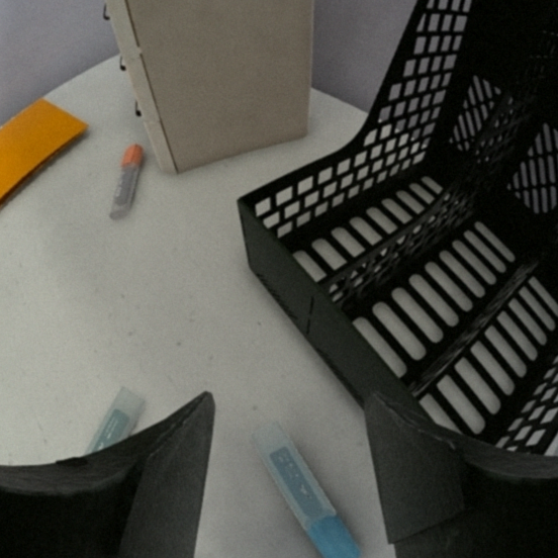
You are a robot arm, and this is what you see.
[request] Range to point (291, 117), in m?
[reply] approx. 0.359 m
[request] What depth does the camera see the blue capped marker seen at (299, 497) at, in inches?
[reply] approx. 7.2 in
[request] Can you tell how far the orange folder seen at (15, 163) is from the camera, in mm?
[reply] approx. 394 mm
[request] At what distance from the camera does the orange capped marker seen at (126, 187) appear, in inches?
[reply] approx. 13.2 in
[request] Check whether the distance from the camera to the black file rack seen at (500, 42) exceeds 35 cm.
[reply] nope
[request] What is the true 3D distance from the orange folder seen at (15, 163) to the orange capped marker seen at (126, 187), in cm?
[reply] approx. 28.5 cm
